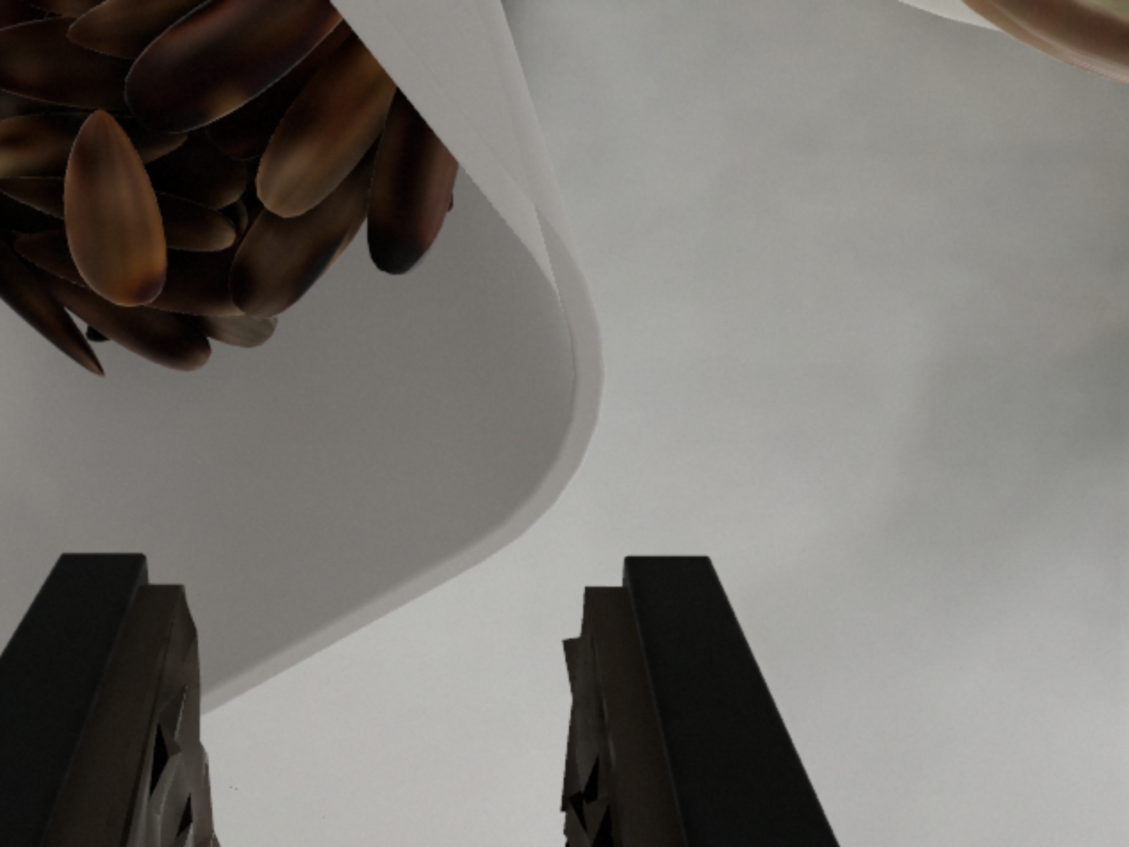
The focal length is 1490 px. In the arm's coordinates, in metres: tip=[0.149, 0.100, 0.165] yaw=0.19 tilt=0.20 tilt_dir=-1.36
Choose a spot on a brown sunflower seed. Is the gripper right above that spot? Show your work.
Brown sunflower seed: pixel (182, 72)
Where the gripper would land: (410, 169)
Offset right in the picture ~ -0.018 m
Offset up in the picture ~ 0.011 m
Picture right, in the arm's axes = (cos(yaw), sin(yaw)) = (cos(0.19), sin(0.19)) = (0.982, 0.189)
Picture up, in the arm's axes = (-sin(yaw), cos(yaw)) = (-0.189, 0.982)
Move = offset right * picture right + offset up * picture up = -0.018 * (0.982, 0.189) + 0.011 * (-0.189, 0.982) = (-0.020, 0.007) m
Target = tip + move = (0.149, 0.100) + (-0.020, 0.007) = (0.129, 0.107) m
Length of the move = sqrt((-0.020)**2 + 0.007**2) = 0.021 m
Lined up (within 0.02 m)? 0.021 >= 0.02, so no
